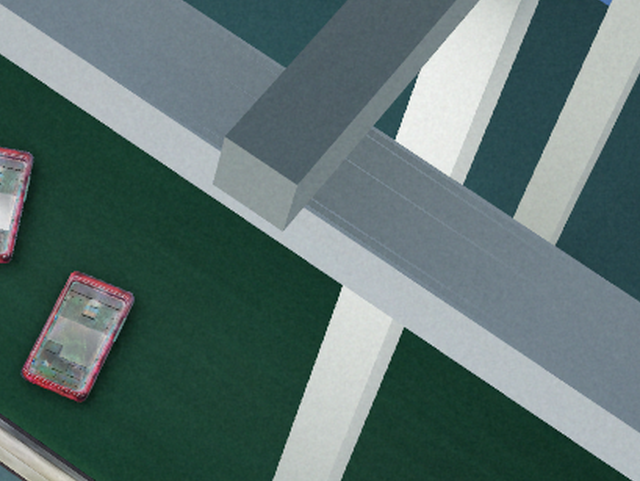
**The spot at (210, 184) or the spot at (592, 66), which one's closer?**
The spot at (210, 184)

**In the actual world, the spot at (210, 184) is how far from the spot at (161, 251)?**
1.15 m

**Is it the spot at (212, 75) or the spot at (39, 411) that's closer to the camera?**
The spot at (212, 75)

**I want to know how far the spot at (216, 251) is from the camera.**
2.31 m

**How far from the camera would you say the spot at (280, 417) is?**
2.23 m

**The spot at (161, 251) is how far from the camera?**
2.30 m

